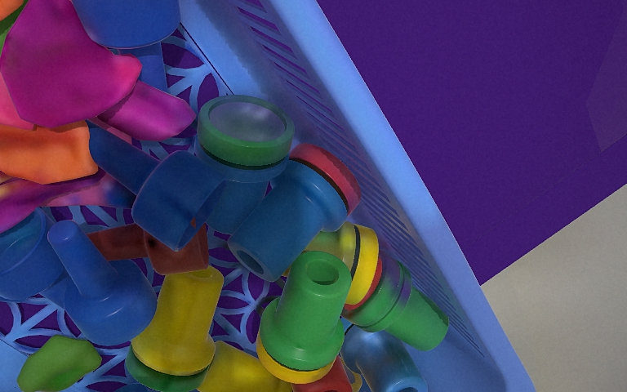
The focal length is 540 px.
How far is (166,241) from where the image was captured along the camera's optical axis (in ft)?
0.37

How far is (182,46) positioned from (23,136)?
0.04 m

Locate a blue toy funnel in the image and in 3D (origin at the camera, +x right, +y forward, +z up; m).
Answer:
[109,295], at (-0.048, 0.128, -0.024)

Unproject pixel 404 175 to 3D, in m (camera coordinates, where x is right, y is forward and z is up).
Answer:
(0.018, 0.107, 0.004)

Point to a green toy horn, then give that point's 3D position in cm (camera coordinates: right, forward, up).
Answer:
[287,349], at (-0.6, 13.6, -3.9)

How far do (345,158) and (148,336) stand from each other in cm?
7.0

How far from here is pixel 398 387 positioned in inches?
6.04

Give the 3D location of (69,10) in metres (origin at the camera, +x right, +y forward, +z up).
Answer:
(-0.045, 0.101, 0.035)

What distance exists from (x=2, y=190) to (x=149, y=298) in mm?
42

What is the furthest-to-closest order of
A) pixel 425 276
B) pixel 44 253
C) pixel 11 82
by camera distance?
pixel 425 276 → pixel 44 253 → pixel 11 82

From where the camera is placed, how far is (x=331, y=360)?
0.14 m

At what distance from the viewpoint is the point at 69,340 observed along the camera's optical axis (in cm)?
14.8

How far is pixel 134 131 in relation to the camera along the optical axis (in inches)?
4.73

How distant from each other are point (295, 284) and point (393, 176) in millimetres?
38

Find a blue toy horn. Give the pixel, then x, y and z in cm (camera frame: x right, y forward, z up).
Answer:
[316, 185], at (0.1, 12.7, 0.2)

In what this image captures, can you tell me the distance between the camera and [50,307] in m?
0.14

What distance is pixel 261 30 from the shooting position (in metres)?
0.11

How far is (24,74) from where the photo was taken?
0.324ft

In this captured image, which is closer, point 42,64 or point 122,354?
point 42,64

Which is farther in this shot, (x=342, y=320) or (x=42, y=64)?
(x=342, y=320)
